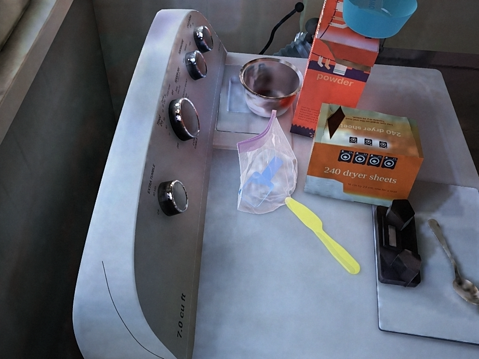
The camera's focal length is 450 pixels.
How wide do my fingers need to spread to hold the black holder?
(1) 3.9 cm (2) 2.4 cm (3) 6.6 cm
Answer: (3) 6.6 cm
The dryer knob at column 196, row 59 is how far from the silver metal bowl at column 267, row 74?
(1) 34.9 cm (2) 18.8 cm (3) 64.6 cm
Answer: (2) 18.8 cm
How far is the black holder from where the picture was taken?
(1) 45.2 cm (2) 72.7 cm
Answer: (2) 72.7 cm
How far into the scene is the silver metal bowl, counting from the camera?
(1) 32.2 cm (2) 161.5 cm (3) 55.1 cm (4) 94.4 cm
Answer: (4) 94.4 cm
Length of the black holder?
(1) 14.0 cm (2) 27.6 cm (3) 7.1 cm (4) 3.6 cm
Answer: (1) 14.0 cm
